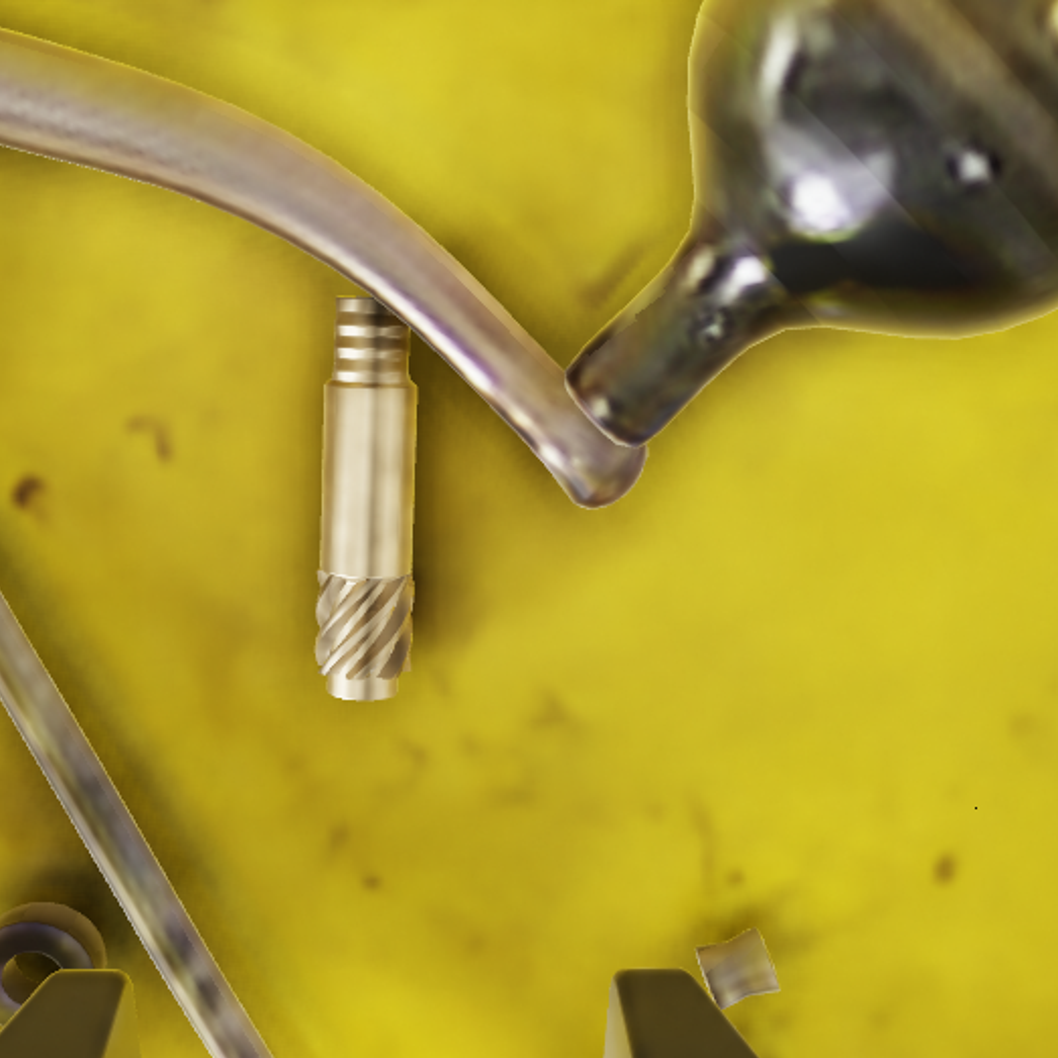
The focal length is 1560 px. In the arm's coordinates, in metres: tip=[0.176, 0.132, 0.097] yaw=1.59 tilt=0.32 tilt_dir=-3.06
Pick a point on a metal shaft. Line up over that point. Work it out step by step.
Metal shaft: at (61, 739)
Spot straight below the gripper: (397, 749)
Offset right in the image ≈ -0.028 m
Offset up in the image ≈ 0.003 m
Image right, in the arm's axes = (cos(yaw), sin(yaw)) = (cos(1.59), sin(1.59)) = (-0.019, 1.000)
Image up, in the arm's axes = (-sin(yaw), cos(yaw)) = (-1.000, -0.019)
Move = offset right × image right + offset up × image up = -0.028 × (-0.019, 1.000) + 0.003 × (-1.000, -0.019) = (-0.002, -0.028) m
New position = tip + move = (0.176, 0.132) + (-0.002, -0.028) = (0.174, 0.104) m
Distance to move = √((-0.002)² + (-0.028)²) = 0.028 m
Lined up before moving (within 0.02 m)? 0.028 ≥ 0.02, so no
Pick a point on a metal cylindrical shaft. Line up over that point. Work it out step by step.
Metal cylindrical shaft: at (381, 442)
Spot straight below the gripper: (397, 749)
Offset right in the image ≈ -0.001 m
Offset up in the image ≈ 0.029 m
Image right, in the arm's axes = (cos(yaw), sin(yaw)) = (cos(1.59), sin(1.59)) = (-0.019, 1.000)
Image up, in the arm's axes = (-sin(yaw), cos(yaw)) = (-1.000, -0.019)
Move = offset right × image right + offset up × image up = -0.001 × (-0.019, 1.000) + 0.029 × (-1.000, -0.019) = (-0.029, -0.002) m
New position = tip + move = (0.176, 0.132) + (-0.029, -0.002) = (0.147, 0.130) m
Distance to move = √((-0.029)² + (-0.002)²) = 0.029 m
Lined up before moving (within 0.02 m)? 0.029 ≥ 0.02, so no
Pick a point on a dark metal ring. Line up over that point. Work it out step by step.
Dark metal ring: at (7, 937)
Spot straight below the gripper: (397, 749)
Offset right in the image ≈ -0.034 m
Offset up in the image ≈ -0.015 m
Image right, in the arm's axes = (cos(yaw), sin(yaw)) = (cos(1.59), sin(1.59)) = (-0.019, 1.000)
Image up, in the arm's axes = (-sin(yaw), cos(yaw)) = (-1.000, -0.019)
Move = offset right × image right + offset up × image up = -0.034 × (-0.019, 1.000) + (-0.015) × (-1.000, -0.019) = (0.016, -0.034) m
New position = tip + move = (0.176, 0.132) + (0.016, -0.034) = (0.192, 0.098) m
Distance to move = √(0.016² + (-0.034)²) = 0.038 m
Lined up before moving (within 0.02 m)? 0.038 ≥ 0.02, so no
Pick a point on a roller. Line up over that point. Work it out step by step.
Roller: at (745, 963)
Spot straight below the gripper: (397, 749)
Offset right in the image ≈ 0.031 m
Offset up in the image ≈ -0.017 m
Image right, in the arm's axes = (cos(yaw), sin(yaw)) = (cos(1.59), sin(1.59)) = (-0.019, 1.000)
Image up, in the arm's axes = (-sin(yaw), cos(yaw)) = (-1.000, -0.019)
Move = offset right × image right + offset up × image up = 0.031 × (-0.019, 1.000) + (-0.017) × (-1.000, -0.019) = (0.016, 0.031) m
New position = tip + move = (0.176, 0.132) + (0.016, 0.031) = (0.192, 0.163) m
Distance to move = √(0.016² + 0.031²) = 0.035 m
Lined up before moving (within 0.02 m)? 0.035 ≥ 0.02, so no
